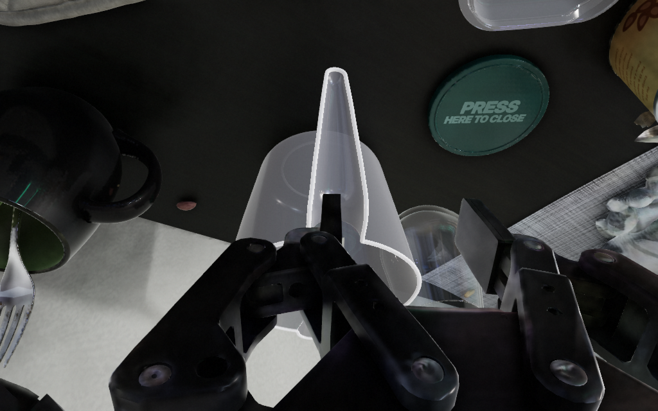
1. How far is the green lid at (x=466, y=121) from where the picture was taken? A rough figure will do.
31 centimeters
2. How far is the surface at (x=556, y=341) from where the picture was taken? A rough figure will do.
8 centimeters
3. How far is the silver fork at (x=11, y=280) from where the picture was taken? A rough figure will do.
27 centimeters
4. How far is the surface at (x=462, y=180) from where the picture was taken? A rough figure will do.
37 centimeters
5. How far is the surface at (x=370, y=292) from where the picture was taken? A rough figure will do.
9 centimeters
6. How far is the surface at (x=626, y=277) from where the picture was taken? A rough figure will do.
11 centimeters
